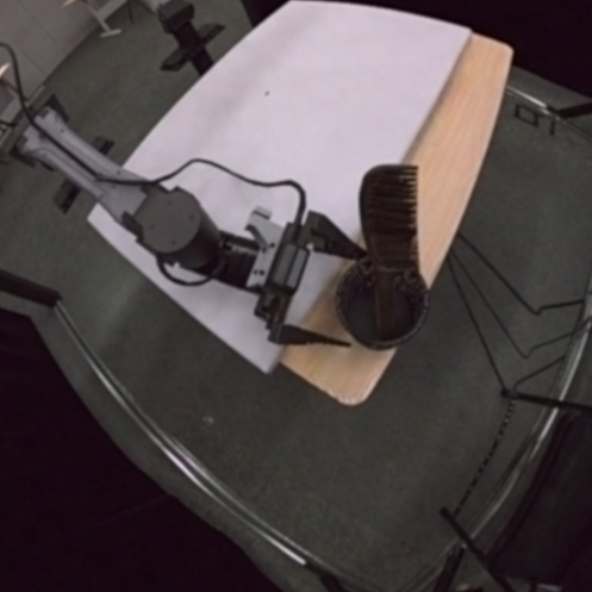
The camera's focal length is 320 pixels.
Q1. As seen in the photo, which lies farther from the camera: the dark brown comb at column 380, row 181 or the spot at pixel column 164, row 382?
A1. The spot at pixel column 164, row 382, I'd say.

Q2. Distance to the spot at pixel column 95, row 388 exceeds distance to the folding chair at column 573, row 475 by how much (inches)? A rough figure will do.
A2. I'd say 31 inches.

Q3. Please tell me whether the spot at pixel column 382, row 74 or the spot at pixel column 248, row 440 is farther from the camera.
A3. the spot at pixel column 248, row 440

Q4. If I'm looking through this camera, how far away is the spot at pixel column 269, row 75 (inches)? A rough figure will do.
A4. Close to 20 inches.

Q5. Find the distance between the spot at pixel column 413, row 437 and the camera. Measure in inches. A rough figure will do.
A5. Roughly 34 inches from the viewpoint.

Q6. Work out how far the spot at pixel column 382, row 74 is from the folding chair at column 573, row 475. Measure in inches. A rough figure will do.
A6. Around 34 inches, point to point.

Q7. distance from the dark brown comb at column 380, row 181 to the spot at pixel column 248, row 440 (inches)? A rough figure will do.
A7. ~38 inches

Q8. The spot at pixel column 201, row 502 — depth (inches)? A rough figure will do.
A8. About 37 inches from the camera.

